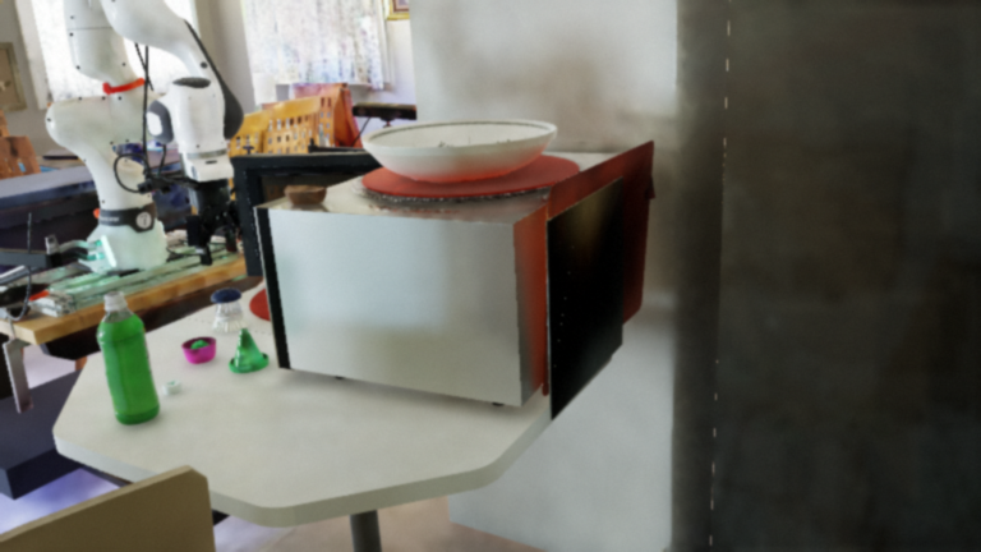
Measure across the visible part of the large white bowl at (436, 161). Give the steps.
Physical span ≈ 28.1 cm
Edge pixels: (367, 150), (542, 150)
Span in the image = 542 − 367 = 175 px
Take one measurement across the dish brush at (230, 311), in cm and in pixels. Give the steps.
Physical span ≈ 8.8 cm
Edge pixels: (229, 287), (231, 331)
Span in the image = √((231 − 229)² + (331 − 287)²) = 44 px
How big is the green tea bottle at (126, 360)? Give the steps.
Physical span ≈ 20.8 cm
Edge pixels: (112, 291), (139, 424)
Span in the image = √((139 − 112)² + (424 − 291)²) = 136 px
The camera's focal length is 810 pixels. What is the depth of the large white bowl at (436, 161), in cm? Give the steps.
Distance from the camera = focal length × physical span / span in the image = 810 × 28.1 / 175 = 130.1 cm
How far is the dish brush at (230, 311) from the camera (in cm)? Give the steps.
Distance from the camera = focal length × physical span / span in the image = 810 × 8.8 / 44 = 162.0 cm
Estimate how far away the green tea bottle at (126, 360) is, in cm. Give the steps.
Distance from the camera = focal length × physical span / span in the image = 810 × 20.8 / 136 = 123.9 cm
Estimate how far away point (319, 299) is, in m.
1.28
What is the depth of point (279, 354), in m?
1.36
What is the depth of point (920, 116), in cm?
131.6
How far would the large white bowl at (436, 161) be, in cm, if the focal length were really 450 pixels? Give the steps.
Distance from the camera = focal length × physical span / span in the image = 450 × 28.1 / 175 = 72.3 cm
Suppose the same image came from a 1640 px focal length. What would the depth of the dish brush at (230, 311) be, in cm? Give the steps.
Distance from the camera = focal length × physical span / span in the image = 1640 × 8.8 / 44 = 328.0 cm
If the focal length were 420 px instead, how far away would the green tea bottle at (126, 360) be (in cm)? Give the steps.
Distance from the camera = focal length × physical span / span in the image = 420 × 20.8 / 136 = 64.2 cm
